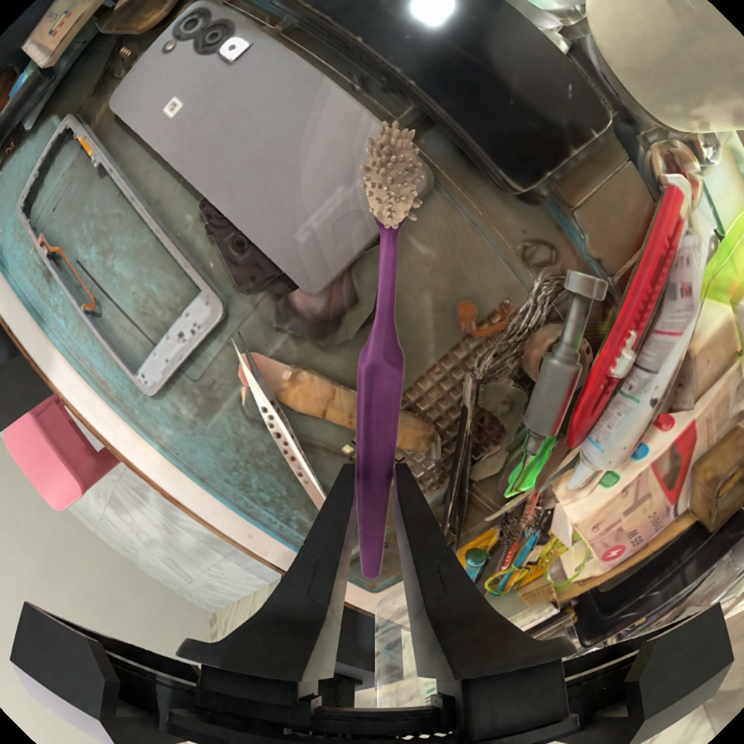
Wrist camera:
Distance of the black phone at <527, 108> from the gripper fingertips? I need it in meters. Digits only.
Answer: 0.151
What side-to-side motion aligns the claw with the grey phone back cover at <290, 125>? I need it in meters. Digits only. Positive means right.
Answer: -0.033
In the direction the gripper is pointing, how far off is the grey phone back cover at <290, 125>? I need it in meters. Digits only.
Answer: 0.084
